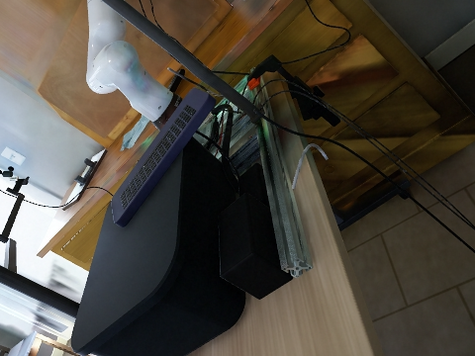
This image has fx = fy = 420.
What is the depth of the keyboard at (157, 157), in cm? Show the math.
Actual size ≈ 36.7 cm
Edges: (113, 219), (206, 92)
Size in pixels = √((206 − 113)² + (219 − 92)²) = 157 px
Depth = focal length × actual size / size in pixels = 420 × 36.7 / 157 = 98.2 cm
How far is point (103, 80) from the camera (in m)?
1.196
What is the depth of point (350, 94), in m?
1.358
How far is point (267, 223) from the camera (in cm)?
76.9
